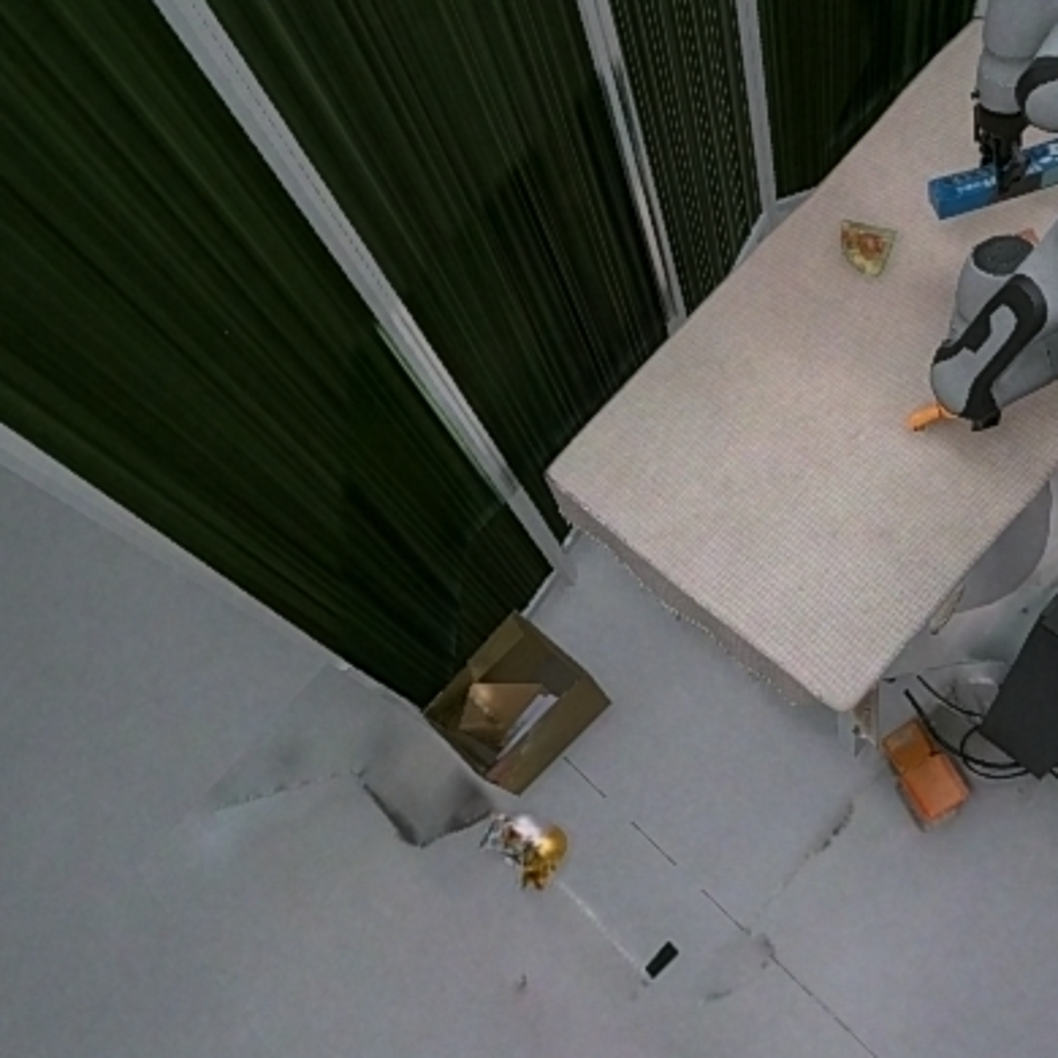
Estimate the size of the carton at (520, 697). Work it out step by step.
Physical size: about 30.6 cm
Opposite edges: (461, 758), (565, 653)
Apparent size = sqrt((565 - 461)^2 + (758 - 653)^2) = 148 px
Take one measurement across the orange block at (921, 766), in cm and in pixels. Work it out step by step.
Physical size: about 17.1 cm
Opposite edges: (897, 730), (949, 808)
Apparent size = sqrt((949 - 897)^2 + (808 - 730)^2) = 94 px
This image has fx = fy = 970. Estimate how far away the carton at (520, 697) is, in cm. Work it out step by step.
Distance = focal length * physical size / apparent size = 970 * 30.6 / 148 = 200.6 cm
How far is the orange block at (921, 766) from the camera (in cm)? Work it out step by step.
Distance = focal length * physical size / apparent size = 970 * 17.1 / 94 = 176.5 cm
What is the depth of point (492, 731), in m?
1.919
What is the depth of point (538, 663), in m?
2.176
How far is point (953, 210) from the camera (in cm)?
146.1
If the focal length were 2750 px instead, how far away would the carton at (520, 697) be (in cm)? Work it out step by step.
Distance = focal length * physical size / apparent size = 2750 * 30.6 / 148 = 568.6 cm
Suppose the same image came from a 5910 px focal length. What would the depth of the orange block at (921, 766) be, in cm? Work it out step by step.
Distance = focal length * physical size / apparent size = 5910 * 17.1 / 94 = 1075.1 cm
